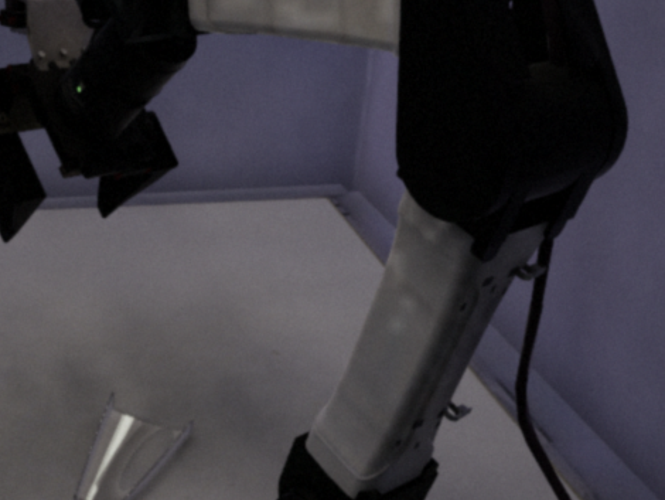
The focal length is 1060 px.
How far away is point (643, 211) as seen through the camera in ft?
3.009

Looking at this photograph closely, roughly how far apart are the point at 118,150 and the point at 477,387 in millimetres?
445

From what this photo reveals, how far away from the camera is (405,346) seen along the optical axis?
56.1 cm

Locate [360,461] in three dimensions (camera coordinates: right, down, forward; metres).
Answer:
(0.015, 0.120, 0.602)

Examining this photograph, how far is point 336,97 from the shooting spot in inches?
56.55

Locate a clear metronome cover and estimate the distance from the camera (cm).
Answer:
(98, 499), 81.0 cm

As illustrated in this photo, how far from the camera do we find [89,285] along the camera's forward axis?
44.73 inches

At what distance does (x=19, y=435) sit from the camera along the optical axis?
0.875 m

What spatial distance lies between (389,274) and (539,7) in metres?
0.148

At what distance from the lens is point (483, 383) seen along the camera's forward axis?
1.045 m

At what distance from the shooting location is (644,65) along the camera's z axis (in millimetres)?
909

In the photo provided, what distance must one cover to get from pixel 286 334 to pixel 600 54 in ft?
2.035

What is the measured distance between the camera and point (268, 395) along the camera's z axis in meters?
0.977

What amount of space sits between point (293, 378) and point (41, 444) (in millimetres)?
255

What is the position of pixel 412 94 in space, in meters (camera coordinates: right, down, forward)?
(0.035, -0.070, 0.491)
